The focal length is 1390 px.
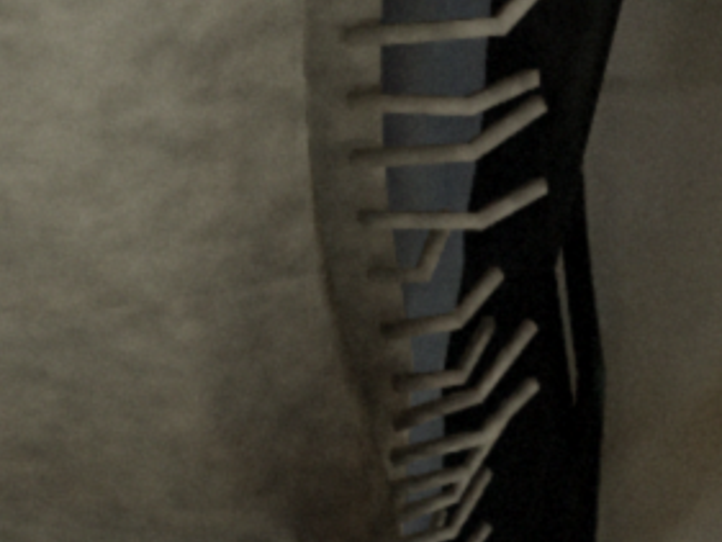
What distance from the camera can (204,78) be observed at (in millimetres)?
65

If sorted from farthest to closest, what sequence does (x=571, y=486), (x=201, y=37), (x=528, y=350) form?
(x=528, y=350)
(x=571, y=486)
(x=201, y=37)

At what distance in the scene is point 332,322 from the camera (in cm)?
8.9

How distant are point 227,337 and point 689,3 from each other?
0.36m

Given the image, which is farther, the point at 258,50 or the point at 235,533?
the point at 235,533

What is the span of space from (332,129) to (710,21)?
1.144 feet

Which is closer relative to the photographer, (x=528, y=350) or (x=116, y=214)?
(x=116, y=214)

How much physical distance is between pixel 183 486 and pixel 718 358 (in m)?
0.28

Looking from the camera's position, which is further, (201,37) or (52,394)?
(52,394)

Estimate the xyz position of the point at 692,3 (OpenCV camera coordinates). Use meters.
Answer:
(0.097, -0.078, 0.416)

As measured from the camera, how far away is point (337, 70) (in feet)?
0.27

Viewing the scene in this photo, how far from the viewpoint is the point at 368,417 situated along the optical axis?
101 mm

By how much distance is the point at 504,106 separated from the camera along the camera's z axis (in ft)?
0.94

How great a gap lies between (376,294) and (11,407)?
1.03 inches

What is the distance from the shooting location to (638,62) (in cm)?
40.4

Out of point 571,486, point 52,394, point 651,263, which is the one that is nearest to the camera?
point 52,394

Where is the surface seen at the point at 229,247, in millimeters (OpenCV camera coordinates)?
(-7, -1, 77)

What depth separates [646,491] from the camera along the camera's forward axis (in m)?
0.33

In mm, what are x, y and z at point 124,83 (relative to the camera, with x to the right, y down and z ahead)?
(-11, -9, 65)

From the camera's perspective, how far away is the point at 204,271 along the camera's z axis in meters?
0.08

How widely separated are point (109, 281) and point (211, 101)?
0.049 ft

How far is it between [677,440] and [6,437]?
27.2 cm

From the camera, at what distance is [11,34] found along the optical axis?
2.39 inches
